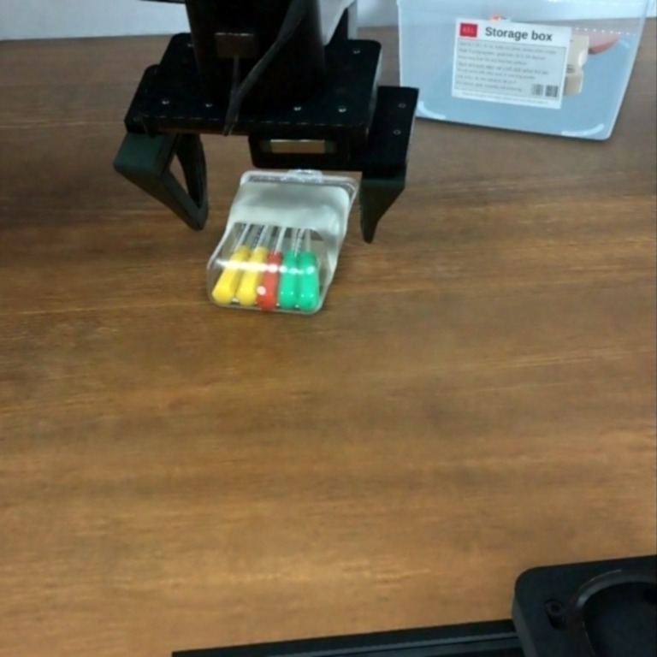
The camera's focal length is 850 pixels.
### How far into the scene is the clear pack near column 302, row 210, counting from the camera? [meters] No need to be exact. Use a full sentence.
As far as I can tell, the clear pack near column 302, row 210 is 0.46 m from the camera.

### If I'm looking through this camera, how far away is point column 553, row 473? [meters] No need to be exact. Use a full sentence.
Relative to the camera, point column 553, row 473 sits at a depth of 0.34 m.

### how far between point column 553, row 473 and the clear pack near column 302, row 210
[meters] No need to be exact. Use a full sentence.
Measured point to point, point column 553, row 473 and the clear pack near column 302, row 210 are 0.20 m apart.

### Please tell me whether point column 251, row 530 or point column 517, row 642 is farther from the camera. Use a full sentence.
For point column 251, row 530 versus point column 517, row 642, the deeper object is point column 251, row 530.

